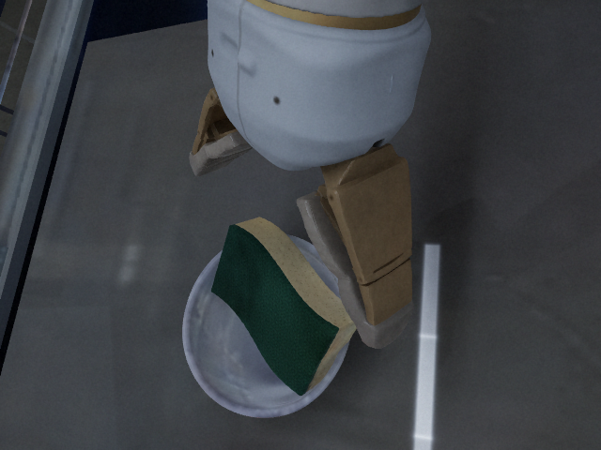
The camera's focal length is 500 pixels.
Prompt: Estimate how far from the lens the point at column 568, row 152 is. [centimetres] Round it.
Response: 38 cm.

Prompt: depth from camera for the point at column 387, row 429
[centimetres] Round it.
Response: 36 cm.

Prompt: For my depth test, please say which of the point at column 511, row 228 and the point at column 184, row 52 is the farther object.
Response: The point at column 184, row 52.

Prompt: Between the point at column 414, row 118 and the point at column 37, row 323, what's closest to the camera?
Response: The point at column 414, row 118.

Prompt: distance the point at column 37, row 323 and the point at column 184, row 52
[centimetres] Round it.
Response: 33 cm.

